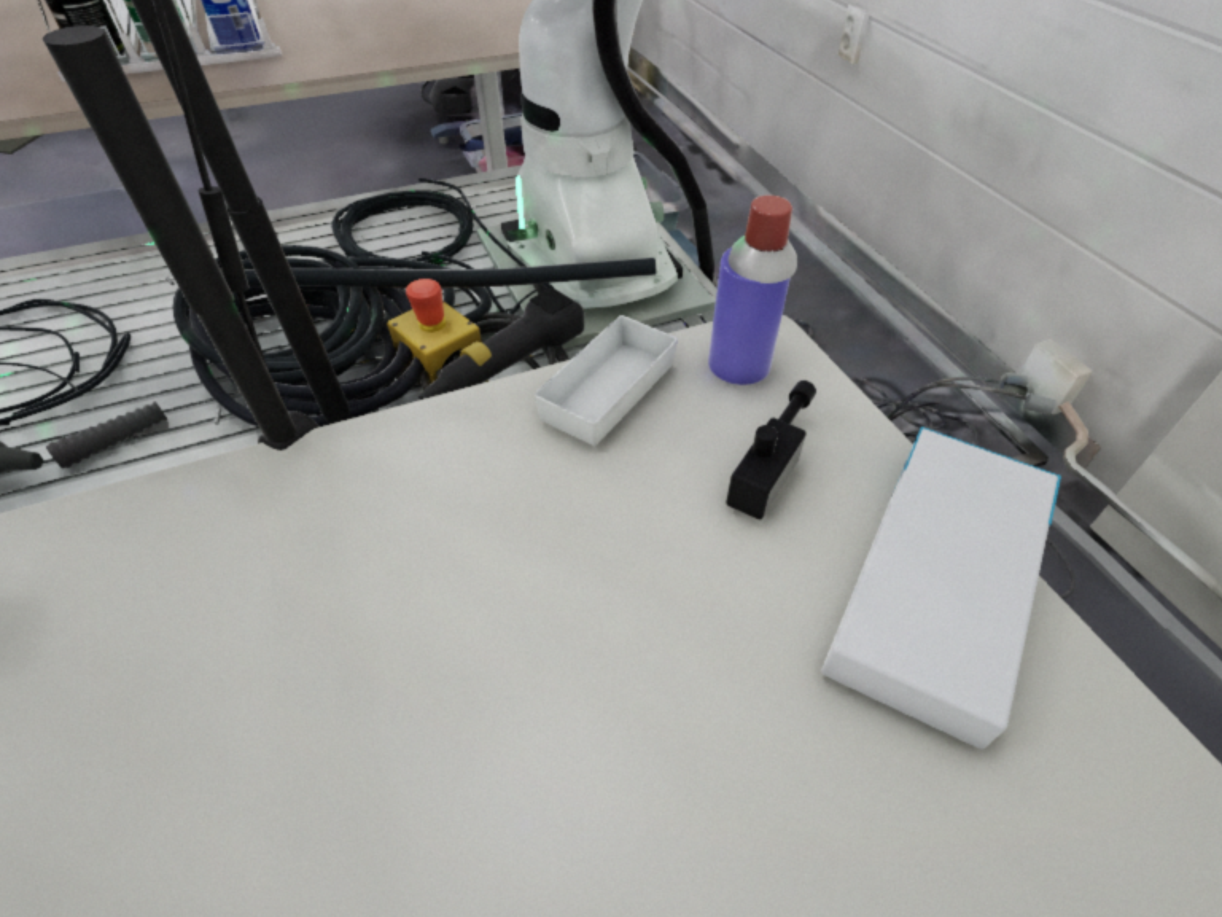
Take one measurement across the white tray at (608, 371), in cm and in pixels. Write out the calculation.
Actual span ≈ 6.4 cm
Edges: (581, 351), (636, 404)
Span in the image = √((636 - 581)² + (404 - 351)²) = 76 px
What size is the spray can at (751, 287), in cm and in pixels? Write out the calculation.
Actual span ≈ 15.2 cm
Edges: (728, 381), (775, 195)
Span in the image = √((775 - 728)² + (381 - 195)²) = 192 px
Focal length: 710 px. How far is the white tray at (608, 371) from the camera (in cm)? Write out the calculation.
Depth = focal length · actual span / span in the image = 710 · 6.4 / 76 = 59.8 cm
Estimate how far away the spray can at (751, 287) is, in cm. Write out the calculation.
Depth = focal length · actual span / span in the image = 710 · 15.2 / 192 = 56.2 cm
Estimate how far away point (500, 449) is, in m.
0.55
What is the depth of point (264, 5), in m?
1.03
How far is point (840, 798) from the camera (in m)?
0.39
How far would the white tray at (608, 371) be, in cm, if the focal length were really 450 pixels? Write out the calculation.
Depth = focal length · actual span / span in the image = 450 · 6.4 / 76 = 37.9 cm
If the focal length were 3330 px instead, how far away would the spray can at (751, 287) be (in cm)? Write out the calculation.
Depth = focal length · actual span / span in the image = 3330 · 15.2 / 192 = 263.6 cm
